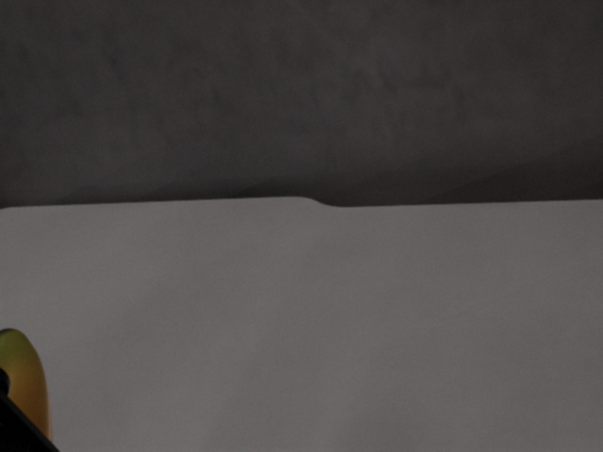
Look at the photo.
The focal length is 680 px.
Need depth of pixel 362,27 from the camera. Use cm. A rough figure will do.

The depth is 57 centimetres.

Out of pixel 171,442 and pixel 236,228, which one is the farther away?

That would be pixel 236,228.

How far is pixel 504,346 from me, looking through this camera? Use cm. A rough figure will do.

42 centimetres from the camera.

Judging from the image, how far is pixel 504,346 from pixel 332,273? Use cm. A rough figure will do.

My estimate is 16 centimetres.

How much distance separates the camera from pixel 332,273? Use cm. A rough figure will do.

Looks like 53 centimetres.

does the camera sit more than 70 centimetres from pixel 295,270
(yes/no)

No

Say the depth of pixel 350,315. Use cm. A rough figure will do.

48 centimetres from the camera.

